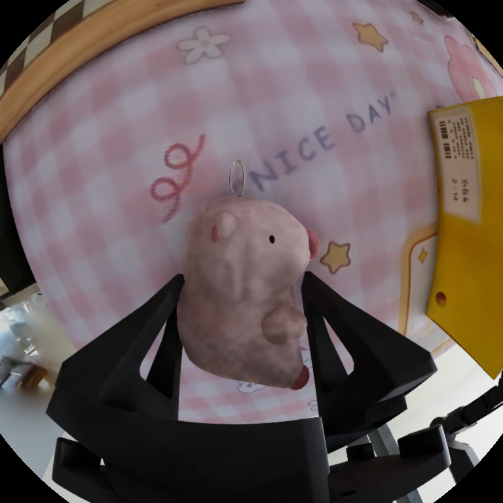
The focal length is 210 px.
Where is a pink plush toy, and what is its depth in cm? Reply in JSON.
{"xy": [258, 306], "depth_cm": 8.3}
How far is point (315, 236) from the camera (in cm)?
10.1
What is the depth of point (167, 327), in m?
0.095
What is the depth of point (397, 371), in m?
0.040
